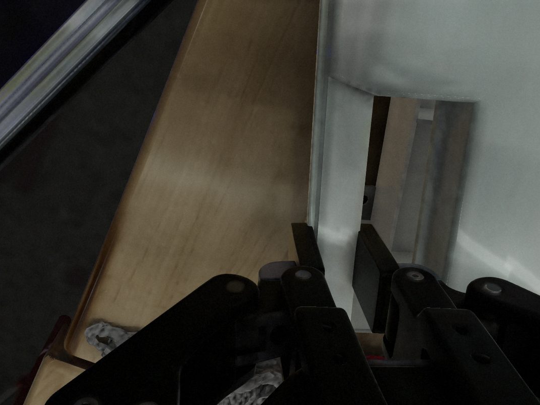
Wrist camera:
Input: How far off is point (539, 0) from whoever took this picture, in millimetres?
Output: 121 mm.
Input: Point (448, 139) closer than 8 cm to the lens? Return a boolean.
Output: False
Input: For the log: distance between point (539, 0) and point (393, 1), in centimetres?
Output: 3.7 cm.
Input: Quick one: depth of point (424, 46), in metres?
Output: 0.130 m.
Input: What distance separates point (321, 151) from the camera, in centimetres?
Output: 15.0 cm.
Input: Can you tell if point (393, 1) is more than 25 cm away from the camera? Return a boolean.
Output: False
